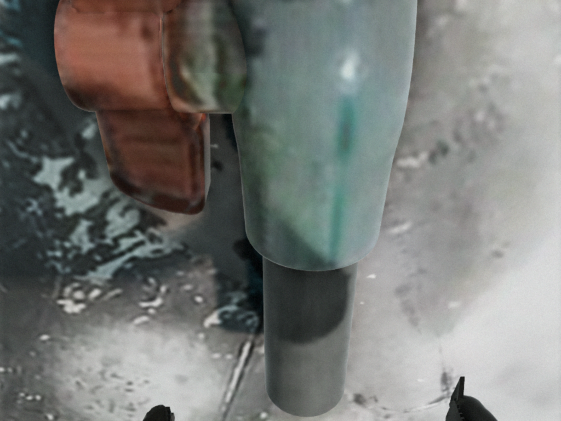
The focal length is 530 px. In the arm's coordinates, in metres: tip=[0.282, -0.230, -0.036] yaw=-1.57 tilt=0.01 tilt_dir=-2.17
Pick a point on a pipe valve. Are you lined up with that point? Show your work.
Pipe valve: pixel (303, 170)
Where the gripper would land: (306, 323)
Gap right in the picture ~ -0.001 m
Gap up in the picture ~ 0.041 m
Picture right, in the arm's axes = (cos(yaw), sin(yaw)) = (cos(-1.57), sin(-1.57)) = (0.001, -1.000)
Picture up, in the arm's axes = (-sin(yaw), cos(yaw)) = (1.000, 0.001)
Move = gap right * picture right + gap up * picture up = -0.001 * (0.001, -1.000) + 0.041 * (1.000, 0.001) = (0.041, 0.001) m
New position = tip + move = (0.282, -0.230) + (0.041, 0.001) = (0.323, -0.229) m
Length of the move = sqrt(0.041**2 + 0.001**2) = 0.041 m
Lined up (within 0.02 m)? 0.041 >= 0.02, so no
